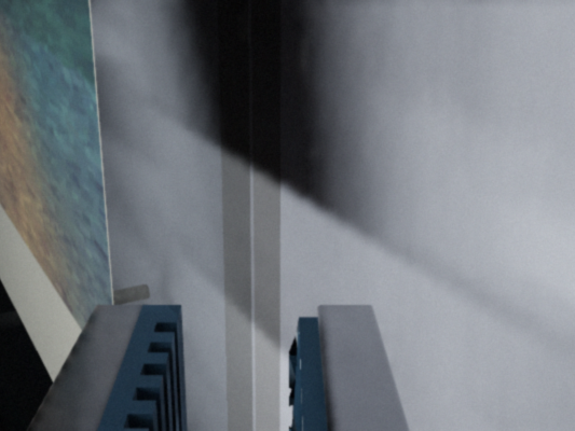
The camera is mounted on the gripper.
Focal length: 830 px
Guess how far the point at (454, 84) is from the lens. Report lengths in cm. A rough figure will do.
12 centimeters.
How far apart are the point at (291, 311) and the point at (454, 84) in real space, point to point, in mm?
102 millimeters.
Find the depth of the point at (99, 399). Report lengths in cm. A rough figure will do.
7 centimeters.
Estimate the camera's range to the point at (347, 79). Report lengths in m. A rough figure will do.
0.15 meters.
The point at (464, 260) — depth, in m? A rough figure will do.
0.13 meters.
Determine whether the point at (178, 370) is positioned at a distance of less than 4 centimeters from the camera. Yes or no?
No.
